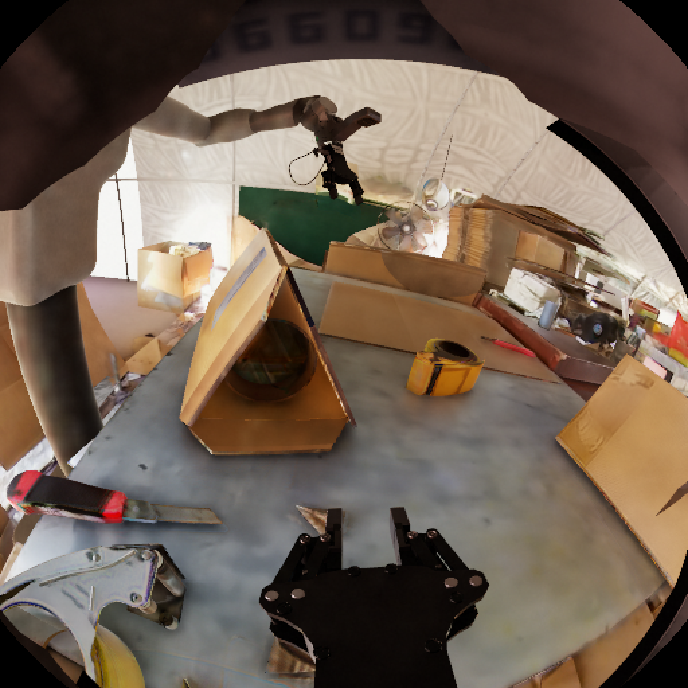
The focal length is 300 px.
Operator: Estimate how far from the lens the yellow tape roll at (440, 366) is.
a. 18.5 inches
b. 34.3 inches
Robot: a
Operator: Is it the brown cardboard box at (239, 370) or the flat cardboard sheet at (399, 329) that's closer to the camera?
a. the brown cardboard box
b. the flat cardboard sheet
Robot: a
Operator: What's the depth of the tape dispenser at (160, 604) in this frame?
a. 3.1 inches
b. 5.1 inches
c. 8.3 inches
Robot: b
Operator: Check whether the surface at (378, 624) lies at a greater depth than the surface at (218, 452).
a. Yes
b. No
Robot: b
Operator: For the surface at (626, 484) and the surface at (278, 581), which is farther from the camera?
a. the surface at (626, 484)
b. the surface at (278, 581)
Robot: a
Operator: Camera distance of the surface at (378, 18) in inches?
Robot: 0.3 inches
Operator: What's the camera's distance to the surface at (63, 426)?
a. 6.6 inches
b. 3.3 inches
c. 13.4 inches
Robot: c
